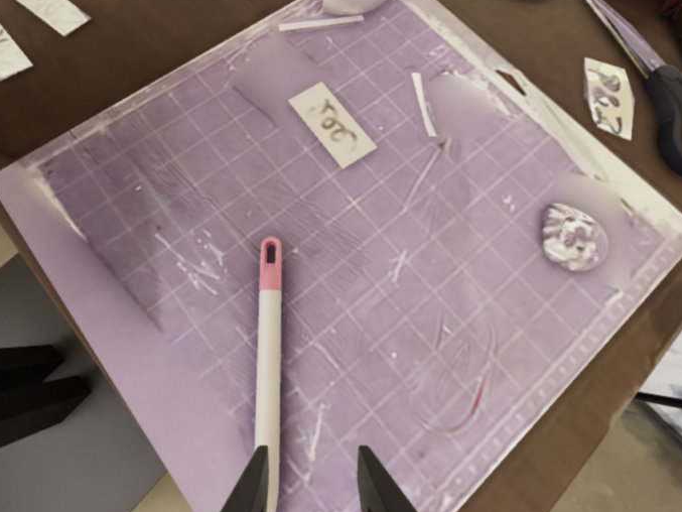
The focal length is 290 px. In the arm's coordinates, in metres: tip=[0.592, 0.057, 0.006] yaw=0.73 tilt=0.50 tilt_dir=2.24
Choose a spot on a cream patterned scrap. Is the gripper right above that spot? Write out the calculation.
Cream patterned scrap: pixel (600, 87)
Where the gripper would land: (304, 406)
Error right in the picture ≈ 0.232 m
Error up in the picture ≈ 0.222 m
Picture right, in the arm's axes = (cos(yaw), sin(yaw)) = (cos(0.73), sin(0.73)) = (0.745, 0.667)
Picture up, in the arm's axes = (-sin(yaw), cos(yaw)) = (-0.667, 0.745)
Move = error right * picture right + error up * picture up = 0.232 * (0.745, 0.667) + 0.222 * (-0.667, 0.745) = (0.025, 0.320) m
New position = tip + move = (0.592, 0.057) + (0.025, 0.320) = (0.617, 0.377) m
Length of the move = sqrt(0.025^2 + 0.320^2) = 0.321 m
Lined up (within 0.02 m)? 0.321 >= 0.02, so no
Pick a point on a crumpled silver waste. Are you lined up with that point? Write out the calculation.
Crumpled silver waste: pixel (575, 244)
Where the gripper would land: (304, 406)
Error right in the picture ≈ 0.170 m
Error up in the picture ≈ 0.093 m
Picture right, in the arm's axes = (cos(yaw), sin(yaw)) = (cos(0.73), sin(0.73)) = (0.745, 0.667)
Picture up, in the arm's axes = (-sin(yaw), cos(yaw)) = (-0.667, 0.745)
Move = error right * picture right + error up * picture up = 0.170 * (0.745, 0.667) + 0.093 * (-0.667, 0.745) = (0.065, 0.183) m
New position = tip + move = (0.592, 0.057) + (0.065, 0.183) = (0.657, 0.240) m
Length of the move = sqrt(0.065^2 + 0.183^2) = 0.194 m
Lined up (within 0.02 m)? 0.194 >= 0.02, so no
